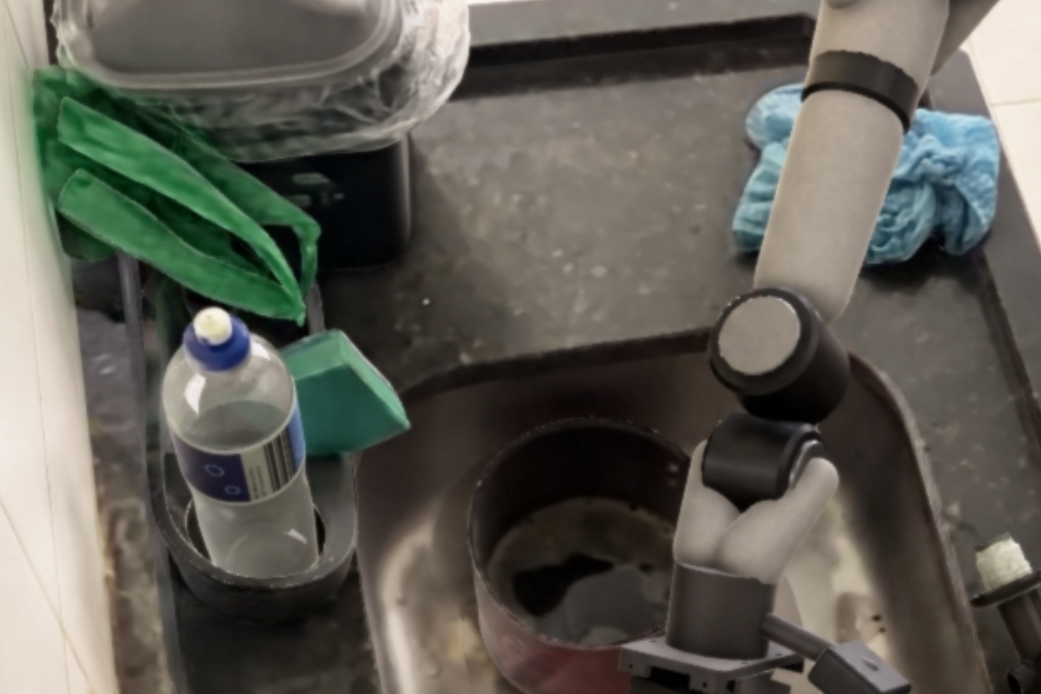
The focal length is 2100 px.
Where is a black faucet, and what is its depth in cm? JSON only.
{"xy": [1040, 653], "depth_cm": 110.8}
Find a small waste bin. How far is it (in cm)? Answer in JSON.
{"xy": [179, 5], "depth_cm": 103.5}
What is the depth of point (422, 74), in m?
1.124
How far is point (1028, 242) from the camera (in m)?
1.278
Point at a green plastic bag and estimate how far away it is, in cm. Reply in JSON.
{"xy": [150, 184], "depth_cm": 107.2}
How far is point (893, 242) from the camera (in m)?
1.268
